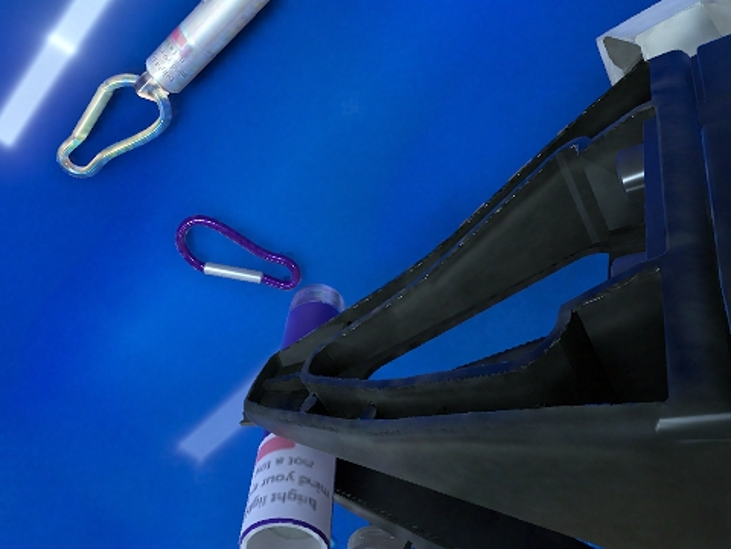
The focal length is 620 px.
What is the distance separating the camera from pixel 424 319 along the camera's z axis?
96 millimetres

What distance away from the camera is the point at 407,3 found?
183 millimetres

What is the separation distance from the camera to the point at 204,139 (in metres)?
0.21

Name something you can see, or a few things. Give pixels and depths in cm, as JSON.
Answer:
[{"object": "white keychain flashlight", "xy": [215, 20], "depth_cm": 17.5}, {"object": "purple carabiner clip", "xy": [186, 252], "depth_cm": 22.3}]

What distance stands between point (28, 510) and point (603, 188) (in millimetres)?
321

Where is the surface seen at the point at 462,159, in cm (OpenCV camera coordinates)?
(3.2, -3.8, 20.7)

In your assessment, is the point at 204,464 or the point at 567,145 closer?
the point at 567,145

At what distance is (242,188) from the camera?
0.702 feet

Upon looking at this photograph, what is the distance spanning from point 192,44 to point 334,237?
79 millimetres

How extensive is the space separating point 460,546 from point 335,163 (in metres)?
0.15

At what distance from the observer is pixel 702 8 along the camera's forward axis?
0.398ft

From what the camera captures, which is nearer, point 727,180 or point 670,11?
point 727,180

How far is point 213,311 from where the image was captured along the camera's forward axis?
240 millimetres

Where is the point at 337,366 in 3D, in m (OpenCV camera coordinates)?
(-0.005, 0.015, 0.100)

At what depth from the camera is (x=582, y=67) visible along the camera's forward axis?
0.19m

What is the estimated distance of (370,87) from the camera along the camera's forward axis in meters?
0.20

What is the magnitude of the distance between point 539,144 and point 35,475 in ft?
0.87

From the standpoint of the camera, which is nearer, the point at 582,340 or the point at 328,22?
the point at 582,340
